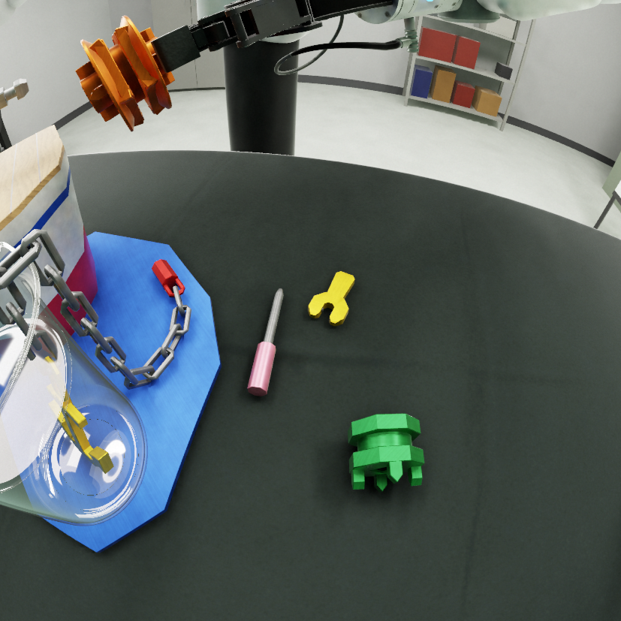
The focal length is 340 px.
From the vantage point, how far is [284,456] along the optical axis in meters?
0.174

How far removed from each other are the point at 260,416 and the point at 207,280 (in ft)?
0.380

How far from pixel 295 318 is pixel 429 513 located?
0.492 ft

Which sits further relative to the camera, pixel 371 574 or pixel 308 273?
pixel 308 273

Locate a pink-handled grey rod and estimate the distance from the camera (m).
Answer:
(260,367), 0.194 m

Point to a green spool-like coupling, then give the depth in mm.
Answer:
[396, 437], 151 mm

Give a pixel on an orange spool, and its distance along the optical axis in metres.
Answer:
[119,76], 0.112 metres

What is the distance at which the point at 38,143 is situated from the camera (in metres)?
0.163

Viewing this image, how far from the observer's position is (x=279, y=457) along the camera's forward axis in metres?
0.174

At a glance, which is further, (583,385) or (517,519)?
(583,385)

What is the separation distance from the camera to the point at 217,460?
0.170 metres

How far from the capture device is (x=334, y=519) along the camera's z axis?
0.153 meters

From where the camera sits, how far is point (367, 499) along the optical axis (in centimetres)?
16.0

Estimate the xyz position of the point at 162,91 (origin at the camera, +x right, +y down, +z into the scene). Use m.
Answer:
(-0.071, -0.104, 0.129)

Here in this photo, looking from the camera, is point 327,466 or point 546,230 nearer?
point 327,466

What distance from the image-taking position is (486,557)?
0.444 ft

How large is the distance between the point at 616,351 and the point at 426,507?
239 mm

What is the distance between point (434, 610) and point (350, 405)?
13.0cm

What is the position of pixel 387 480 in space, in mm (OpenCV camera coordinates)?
(40, 90, 161)

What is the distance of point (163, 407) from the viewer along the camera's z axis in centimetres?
18.1
